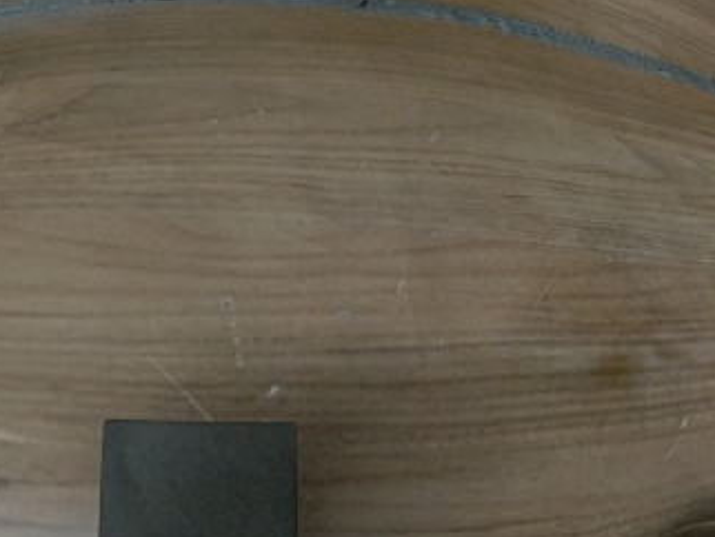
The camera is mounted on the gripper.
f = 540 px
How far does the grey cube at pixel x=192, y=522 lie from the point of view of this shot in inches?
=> 4.7
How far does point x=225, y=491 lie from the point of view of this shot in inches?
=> 4.9
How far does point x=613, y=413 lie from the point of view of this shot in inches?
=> 8.5
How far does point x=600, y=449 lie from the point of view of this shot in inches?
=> 8.2
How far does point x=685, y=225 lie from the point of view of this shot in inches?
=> 10.9
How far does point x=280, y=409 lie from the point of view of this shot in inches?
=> 7.4
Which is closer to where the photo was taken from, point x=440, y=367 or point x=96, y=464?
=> point x=96, y=464
